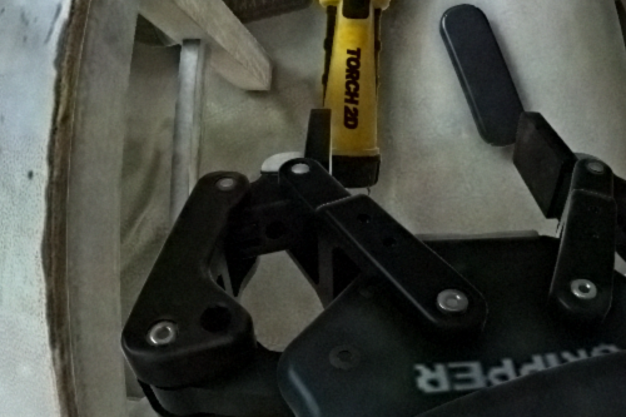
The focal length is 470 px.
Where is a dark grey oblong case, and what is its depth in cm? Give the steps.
Location: (476, 80)
Opposite edges: (456, 5), (510, 145)
Size in pixels = sqrt((510 - 456)**2 + (145 - 5)**2) = 150 px
Actual size ~ 11.2 cm
Distance from the camera = focal length * actual size / size in pixels = 470 * 11.2 / 150 = 35.1 cm
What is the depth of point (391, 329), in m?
0.079
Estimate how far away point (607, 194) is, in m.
0.112
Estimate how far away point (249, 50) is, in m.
0.362
